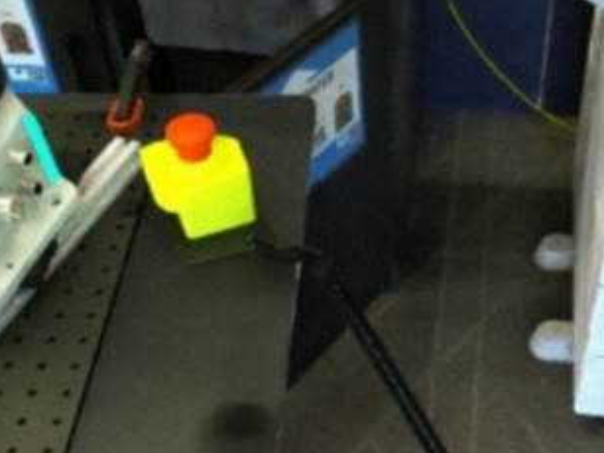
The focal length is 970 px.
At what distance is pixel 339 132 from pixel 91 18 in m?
0.431

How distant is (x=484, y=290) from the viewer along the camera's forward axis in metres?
1.888

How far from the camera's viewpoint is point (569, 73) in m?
2.187

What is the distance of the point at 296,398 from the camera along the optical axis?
1738mm

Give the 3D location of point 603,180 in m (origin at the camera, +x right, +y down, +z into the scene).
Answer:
(0.457, -0.071, 1.451)

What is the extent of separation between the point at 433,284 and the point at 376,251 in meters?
0.220

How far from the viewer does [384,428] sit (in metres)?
1.673

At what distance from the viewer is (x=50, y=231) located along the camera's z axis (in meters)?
0.817

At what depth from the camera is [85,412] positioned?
735mm

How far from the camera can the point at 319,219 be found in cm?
153.9

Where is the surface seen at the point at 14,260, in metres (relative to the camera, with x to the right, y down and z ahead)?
(-0.224, 0.028, 0.791)

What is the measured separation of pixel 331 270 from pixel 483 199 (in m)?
1.292

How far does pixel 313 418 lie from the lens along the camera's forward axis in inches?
67.05

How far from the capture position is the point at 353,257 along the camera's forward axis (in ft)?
5.517

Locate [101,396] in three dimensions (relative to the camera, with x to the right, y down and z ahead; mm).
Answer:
(-150, 128, 745)

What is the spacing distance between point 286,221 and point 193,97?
0.711 ft
